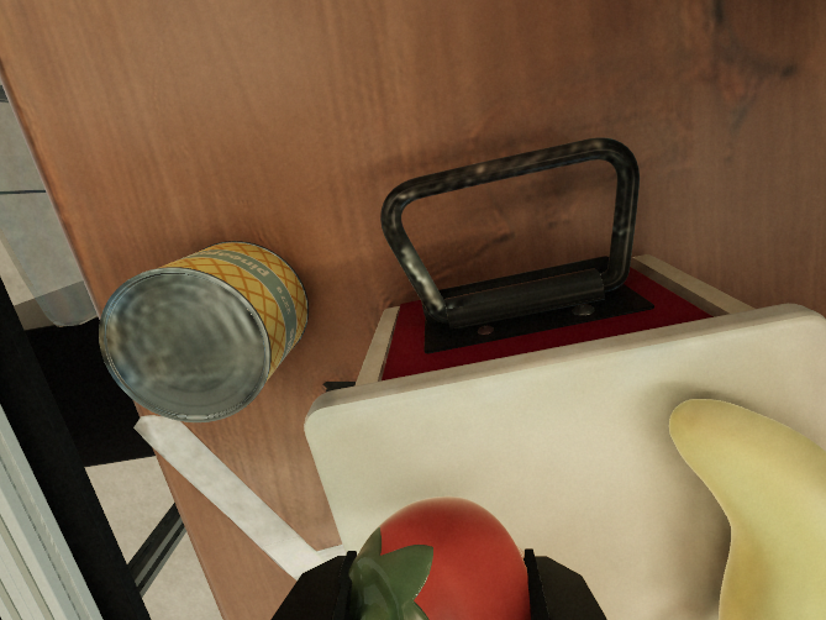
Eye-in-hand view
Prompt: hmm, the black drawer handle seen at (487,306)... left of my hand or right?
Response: right

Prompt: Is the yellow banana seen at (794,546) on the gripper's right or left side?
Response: right

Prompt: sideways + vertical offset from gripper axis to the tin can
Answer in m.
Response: 0.089 m left / 0.032 m up

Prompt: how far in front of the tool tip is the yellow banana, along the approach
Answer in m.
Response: roughly 0.007 m

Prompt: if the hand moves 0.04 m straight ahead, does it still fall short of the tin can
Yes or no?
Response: yes

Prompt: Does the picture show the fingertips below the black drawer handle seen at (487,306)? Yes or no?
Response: yes

